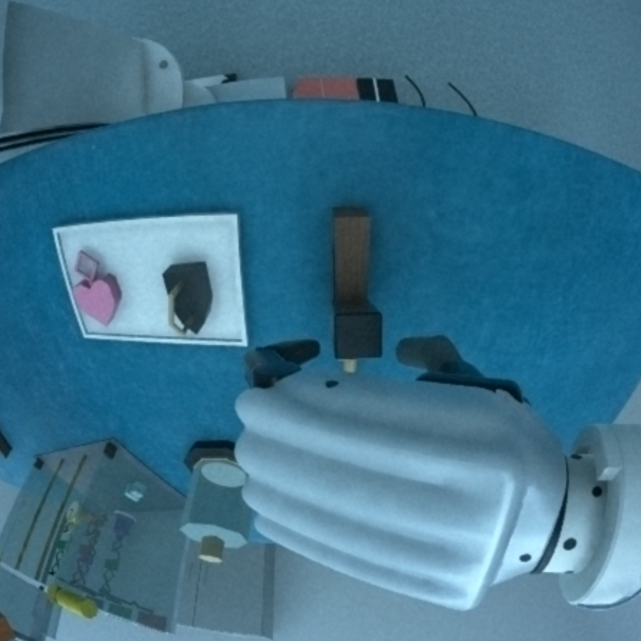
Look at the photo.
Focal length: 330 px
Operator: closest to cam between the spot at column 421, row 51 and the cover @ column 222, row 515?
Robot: The cover @ column 222, row 515.
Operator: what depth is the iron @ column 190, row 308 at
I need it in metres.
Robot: 0.234 metres.
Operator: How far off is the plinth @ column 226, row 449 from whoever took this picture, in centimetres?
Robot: 34.3 centimetres.
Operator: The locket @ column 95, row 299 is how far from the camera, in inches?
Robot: 9.2 inches.
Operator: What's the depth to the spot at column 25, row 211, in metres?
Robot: 0.203 metres.
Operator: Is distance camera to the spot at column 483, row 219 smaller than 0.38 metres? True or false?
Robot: True.
